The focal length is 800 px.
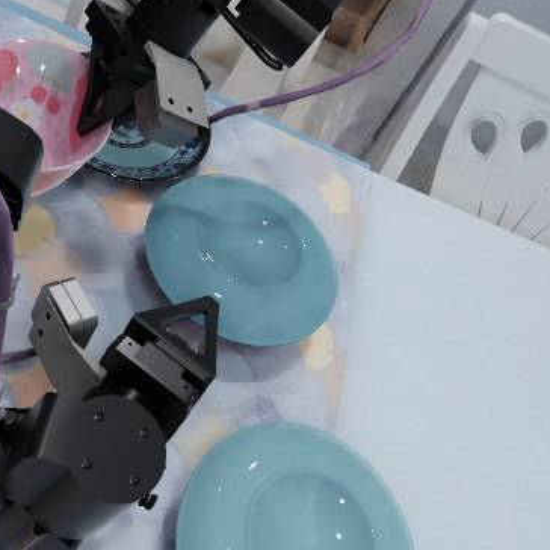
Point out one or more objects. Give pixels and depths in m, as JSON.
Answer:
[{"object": "white chair", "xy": [516, 194], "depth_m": 1.060}, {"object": "blue green plate", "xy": [283, 531], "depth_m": 0.559}]

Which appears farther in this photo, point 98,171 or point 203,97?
point 98,171

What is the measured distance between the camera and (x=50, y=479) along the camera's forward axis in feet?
1.38

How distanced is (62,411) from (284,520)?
0.20 metres

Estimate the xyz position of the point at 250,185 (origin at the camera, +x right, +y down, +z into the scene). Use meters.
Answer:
(-0.023, -0.083, 0.735)

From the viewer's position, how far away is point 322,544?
56.6 cm

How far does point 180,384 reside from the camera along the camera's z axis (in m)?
0.53

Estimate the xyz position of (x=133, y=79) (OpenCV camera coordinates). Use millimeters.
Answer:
(-109, -151, 605)

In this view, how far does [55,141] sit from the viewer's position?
2.213 ft

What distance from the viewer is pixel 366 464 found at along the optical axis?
62.6 cm

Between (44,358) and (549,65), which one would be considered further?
(549,65)

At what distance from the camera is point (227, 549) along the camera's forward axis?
1.764 ft

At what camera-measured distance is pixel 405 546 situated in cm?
59.7

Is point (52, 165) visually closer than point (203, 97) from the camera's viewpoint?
No

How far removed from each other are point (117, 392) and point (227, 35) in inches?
32.76

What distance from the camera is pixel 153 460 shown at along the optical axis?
436mm

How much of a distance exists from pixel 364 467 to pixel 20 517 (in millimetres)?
262

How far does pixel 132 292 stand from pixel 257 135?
26.3 cm
